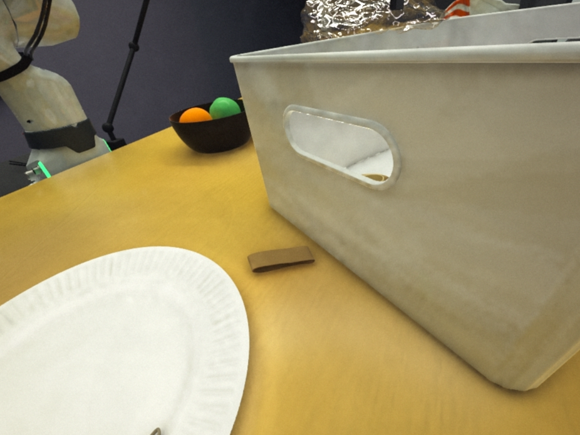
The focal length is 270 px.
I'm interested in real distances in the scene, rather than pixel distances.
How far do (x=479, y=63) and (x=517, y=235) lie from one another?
63 millimetres

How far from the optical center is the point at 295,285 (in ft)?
0.727

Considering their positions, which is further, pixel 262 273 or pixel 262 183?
pixel 262 183

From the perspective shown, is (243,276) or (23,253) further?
(23,253)

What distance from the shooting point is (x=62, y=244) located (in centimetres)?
30.8

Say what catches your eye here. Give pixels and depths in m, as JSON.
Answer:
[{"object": "rubber band", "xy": [302, 254], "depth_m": 0.237}]

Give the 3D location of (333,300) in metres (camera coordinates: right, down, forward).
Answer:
(0.033, 0.062, 0.206)

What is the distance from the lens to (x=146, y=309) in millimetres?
215

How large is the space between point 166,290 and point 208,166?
0.278 meters

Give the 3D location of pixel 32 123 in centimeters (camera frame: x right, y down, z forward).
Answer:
(-49.3, -18.0, 49.5)

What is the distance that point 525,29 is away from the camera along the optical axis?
0.339 metres

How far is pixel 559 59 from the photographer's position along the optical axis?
70 millimetres

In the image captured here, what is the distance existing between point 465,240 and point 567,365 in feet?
0.361

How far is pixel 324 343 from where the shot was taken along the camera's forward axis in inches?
7.04

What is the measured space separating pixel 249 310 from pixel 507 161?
179 mm

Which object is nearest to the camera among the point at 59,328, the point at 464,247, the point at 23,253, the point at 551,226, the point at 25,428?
the point at 551,226

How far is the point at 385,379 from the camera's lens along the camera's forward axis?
0.518ft

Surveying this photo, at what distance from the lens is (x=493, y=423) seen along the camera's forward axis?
137 mm
